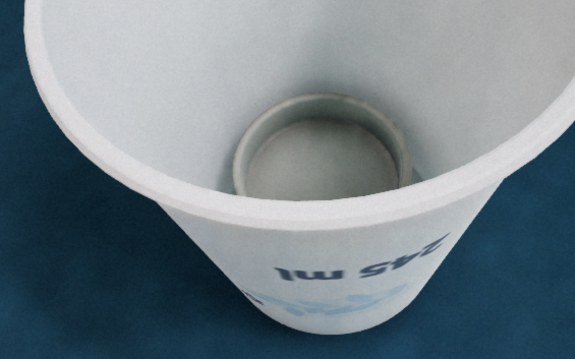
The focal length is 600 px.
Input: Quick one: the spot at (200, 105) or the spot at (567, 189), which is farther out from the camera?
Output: The spot at (567, 189).
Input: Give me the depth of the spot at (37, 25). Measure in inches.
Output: 3 inches.
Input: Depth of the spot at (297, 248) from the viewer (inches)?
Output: 3 inches.
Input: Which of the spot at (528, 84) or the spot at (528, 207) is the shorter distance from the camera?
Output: The spot at (528, 84).
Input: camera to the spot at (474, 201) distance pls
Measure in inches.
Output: 3 inches.
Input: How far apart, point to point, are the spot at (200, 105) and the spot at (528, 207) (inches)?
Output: 3 inches.
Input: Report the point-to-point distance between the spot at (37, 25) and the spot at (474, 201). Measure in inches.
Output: 2 inches.
